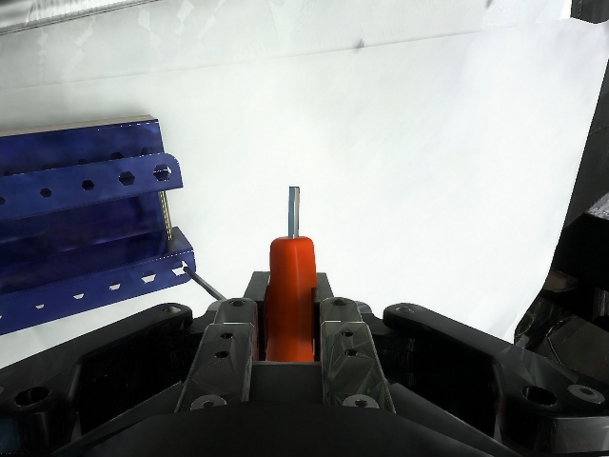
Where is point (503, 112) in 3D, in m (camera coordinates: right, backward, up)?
(0.249, -0.512, 0.145)

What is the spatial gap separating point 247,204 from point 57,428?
1.017 ft

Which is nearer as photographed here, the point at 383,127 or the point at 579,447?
the point at 579,447

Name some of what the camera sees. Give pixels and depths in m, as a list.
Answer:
- blue tool holder [10, 209]: 0.215 m

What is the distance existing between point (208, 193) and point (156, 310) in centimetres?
24.9

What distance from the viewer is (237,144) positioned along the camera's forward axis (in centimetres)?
35.2

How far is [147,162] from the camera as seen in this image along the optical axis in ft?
0.796

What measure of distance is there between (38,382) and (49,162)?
22.2cm

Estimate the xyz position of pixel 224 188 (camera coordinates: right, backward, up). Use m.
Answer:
(-0.072, -0.360, 0.036)

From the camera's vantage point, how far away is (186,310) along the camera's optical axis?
116mm

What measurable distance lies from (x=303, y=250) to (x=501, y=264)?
581 mm

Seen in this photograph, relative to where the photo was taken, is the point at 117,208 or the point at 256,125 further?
the point at 256,125

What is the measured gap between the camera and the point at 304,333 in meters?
0.147

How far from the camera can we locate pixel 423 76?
429mm

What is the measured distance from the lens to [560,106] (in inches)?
22.27

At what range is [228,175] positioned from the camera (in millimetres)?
358

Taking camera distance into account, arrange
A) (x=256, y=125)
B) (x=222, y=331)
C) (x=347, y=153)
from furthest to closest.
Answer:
(x=347, y=153)
(x=256, y=125)
(x=222, y=331)

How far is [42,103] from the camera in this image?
27.2 cm
